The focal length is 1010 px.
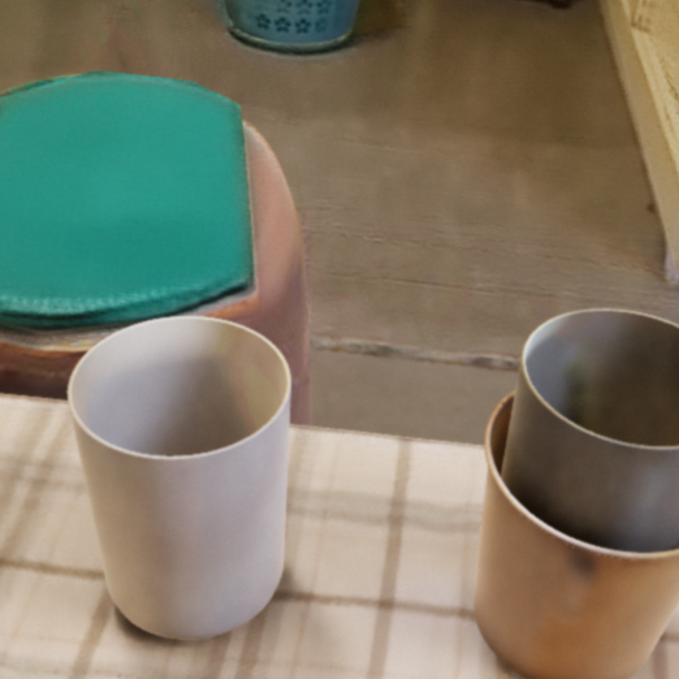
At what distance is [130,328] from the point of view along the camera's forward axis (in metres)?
0.362

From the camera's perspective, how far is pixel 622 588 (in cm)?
32.4

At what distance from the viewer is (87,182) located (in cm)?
71.7

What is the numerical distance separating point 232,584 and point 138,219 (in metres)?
0.378

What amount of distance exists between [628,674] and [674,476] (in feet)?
0.353

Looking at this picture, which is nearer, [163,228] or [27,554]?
[27,554]

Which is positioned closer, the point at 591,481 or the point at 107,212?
the point at 591,481

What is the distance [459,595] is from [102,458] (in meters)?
0.162

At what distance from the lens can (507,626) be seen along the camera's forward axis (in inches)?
14.31

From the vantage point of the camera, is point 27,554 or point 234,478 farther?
point 27,554

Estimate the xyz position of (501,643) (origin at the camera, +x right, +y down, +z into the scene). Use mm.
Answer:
(61, 114, 373)

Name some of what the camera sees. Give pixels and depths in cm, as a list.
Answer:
- tan cup (561, 595): 33.4 cm

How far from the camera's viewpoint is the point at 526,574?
1.113 ft

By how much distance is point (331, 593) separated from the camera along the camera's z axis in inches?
15.78

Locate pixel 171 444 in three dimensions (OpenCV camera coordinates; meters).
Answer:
(-0.066, 0.041, 0.402)

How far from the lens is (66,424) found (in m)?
0.469

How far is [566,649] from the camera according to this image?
351 millimetres

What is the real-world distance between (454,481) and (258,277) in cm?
25.4
